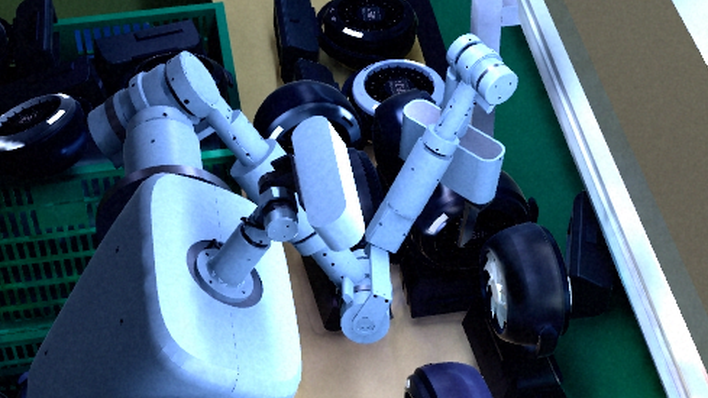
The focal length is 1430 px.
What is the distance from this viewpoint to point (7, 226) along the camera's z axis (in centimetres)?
258.2

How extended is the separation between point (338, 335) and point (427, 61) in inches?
28.79

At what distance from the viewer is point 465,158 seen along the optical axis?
1943 millimetres

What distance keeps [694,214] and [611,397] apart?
1385mm

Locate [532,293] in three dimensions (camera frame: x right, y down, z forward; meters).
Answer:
(0.255, 0.135, 2.042)

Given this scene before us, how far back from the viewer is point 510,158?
2.64m

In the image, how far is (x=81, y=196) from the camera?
2559 mm

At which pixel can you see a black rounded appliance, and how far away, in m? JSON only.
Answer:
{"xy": [521, 345], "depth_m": 2.119}

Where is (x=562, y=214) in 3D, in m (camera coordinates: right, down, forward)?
(0.369, 0.028, 2.529)

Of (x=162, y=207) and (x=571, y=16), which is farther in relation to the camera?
(x=162, y=207)

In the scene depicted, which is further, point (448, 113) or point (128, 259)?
point (448, 113)

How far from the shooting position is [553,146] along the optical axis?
265.9 cm

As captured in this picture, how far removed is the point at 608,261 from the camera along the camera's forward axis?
2323mm

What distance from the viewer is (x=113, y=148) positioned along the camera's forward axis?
1.79 metres

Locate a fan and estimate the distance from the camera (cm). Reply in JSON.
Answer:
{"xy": [54, 104], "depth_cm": 254.3}

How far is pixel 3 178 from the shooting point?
2.49m

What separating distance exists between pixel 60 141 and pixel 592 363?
0.98 meters

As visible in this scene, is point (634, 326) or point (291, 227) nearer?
point (291, 227)

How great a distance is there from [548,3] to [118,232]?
613mm
